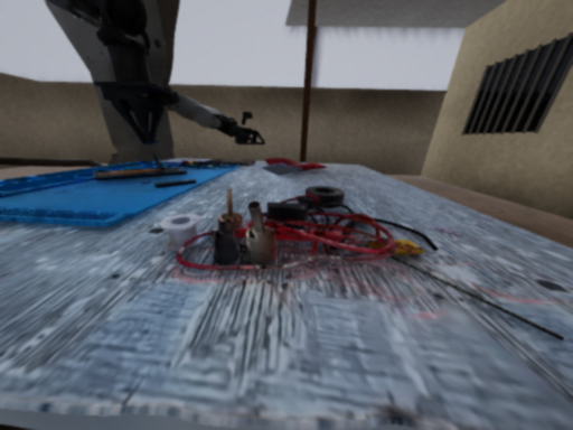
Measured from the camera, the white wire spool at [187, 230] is 0.159 metres away.
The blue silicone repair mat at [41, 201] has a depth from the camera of 0.248 metres.
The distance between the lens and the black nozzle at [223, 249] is 0.139 metres.
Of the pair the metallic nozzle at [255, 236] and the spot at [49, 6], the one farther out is the spot at [49, 6].
